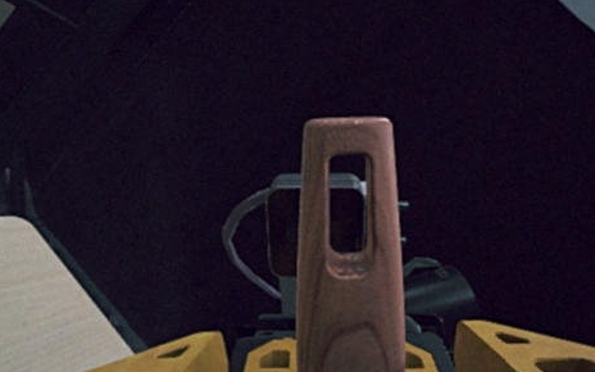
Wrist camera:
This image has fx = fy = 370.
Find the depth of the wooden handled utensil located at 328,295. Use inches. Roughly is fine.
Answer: 3 inches
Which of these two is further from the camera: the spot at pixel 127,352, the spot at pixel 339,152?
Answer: The spot at pixel 127,352
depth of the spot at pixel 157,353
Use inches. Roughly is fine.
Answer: 3 inches
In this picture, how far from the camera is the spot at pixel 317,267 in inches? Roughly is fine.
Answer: 3 inches
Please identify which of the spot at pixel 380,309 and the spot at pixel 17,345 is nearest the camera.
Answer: The spot at pixel 380,309
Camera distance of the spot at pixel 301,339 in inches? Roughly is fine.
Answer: 3 inches
